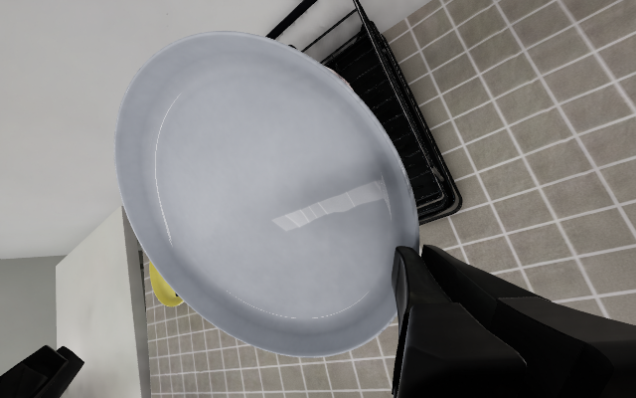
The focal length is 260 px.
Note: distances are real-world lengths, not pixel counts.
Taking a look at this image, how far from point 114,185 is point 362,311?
2.557 ft

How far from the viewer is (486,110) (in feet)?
1.04

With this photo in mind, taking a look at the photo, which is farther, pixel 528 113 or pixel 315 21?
pixel 315 21

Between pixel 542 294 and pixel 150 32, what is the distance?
0.55m

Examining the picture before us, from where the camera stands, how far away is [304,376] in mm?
411

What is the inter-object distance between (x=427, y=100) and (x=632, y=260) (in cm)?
26.6

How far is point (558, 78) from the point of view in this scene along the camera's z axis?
283mm

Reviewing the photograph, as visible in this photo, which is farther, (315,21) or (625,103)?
(315,21)

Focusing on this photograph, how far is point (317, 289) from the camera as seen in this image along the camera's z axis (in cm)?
16.1

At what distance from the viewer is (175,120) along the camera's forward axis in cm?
15.2

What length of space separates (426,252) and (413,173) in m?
0.26

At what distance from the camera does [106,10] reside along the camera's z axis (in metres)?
0.29

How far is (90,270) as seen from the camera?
0.89 meters

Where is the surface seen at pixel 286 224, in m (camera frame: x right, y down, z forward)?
(-0.018, 0.015, 0.151)

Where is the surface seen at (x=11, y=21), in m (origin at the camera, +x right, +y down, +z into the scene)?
(-0.332, -0.192, 0.279)

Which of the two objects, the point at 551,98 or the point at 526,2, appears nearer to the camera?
the point at 551,98

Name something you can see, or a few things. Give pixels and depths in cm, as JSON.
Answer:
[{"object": "black dish rack", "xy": [430, 166], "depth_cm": 22.9}]

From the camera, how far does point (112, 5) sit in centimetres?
28.6
